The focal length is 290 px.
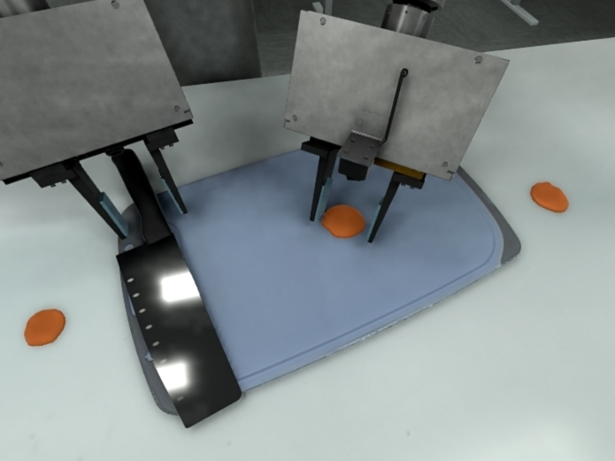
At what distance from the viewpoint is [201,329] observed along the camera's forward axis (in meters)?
0.250

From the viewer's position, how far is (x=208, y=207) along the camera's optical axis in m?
0.333

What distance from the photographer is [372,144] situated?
0.781 ft

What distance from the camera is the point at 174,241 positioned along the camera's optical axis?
0.978ft

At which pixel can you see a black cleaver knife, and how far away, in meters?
[168, 319], 0.254 meters

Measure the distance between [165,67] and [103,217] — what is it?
0.454ft

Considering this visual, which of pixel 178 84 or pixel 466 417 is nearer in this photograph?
pixel 466 417

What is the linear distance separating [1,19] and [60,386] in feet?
0.846

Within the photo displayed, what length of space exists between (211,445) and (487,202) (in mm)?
371

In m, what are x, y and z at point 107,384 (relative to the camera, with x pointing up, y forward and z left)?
(-0.129, 0.233, 0.164)

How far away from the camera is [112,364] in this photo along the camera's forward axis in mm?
243

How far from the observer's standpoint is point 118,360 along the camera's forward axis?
24.4 centimetres

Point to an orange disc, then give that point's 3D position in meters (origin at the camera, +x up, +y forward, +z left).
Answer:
(335,223), at (0.004, 0.316, -0.032)

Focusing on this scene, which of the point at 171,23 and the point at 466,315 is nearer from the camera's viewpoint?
the point at 466,315

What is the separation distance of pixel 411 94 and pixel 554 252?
0.243 meters

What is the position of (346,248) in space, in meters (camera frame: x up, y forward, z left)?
(-0.022, 0.304, -0.042)

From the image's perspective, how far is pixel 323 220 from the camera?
320 millimetres

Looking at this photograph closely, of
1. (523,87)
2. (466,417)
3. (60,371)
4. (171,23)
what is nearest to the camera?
(466,417)

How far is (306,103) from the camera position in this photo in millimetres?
261
